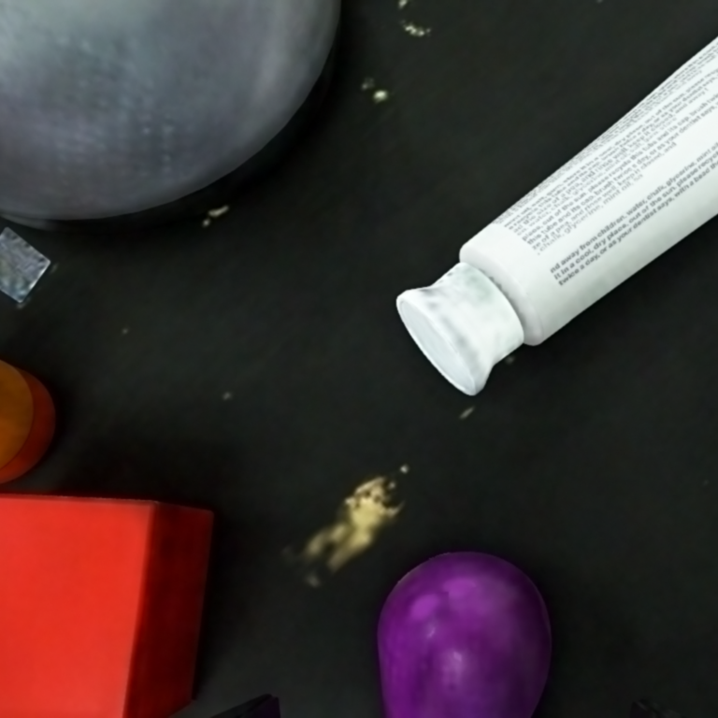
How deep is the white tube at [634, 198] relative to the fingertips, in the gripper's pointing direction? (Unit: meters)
0.102 meters
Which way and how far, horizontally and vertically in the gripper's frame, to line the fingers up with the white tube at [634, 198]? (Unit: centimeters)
4.6 centimeters to the right and 7.0 centimeters up
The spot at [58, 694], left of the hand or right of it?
left
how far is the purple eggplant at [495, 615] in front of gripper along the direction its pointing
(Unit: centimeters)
2.8 centimeters
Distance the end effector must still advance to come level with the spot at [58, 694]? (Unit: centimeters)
1.0 centimeters
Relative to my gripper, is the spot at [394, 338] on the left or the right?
left
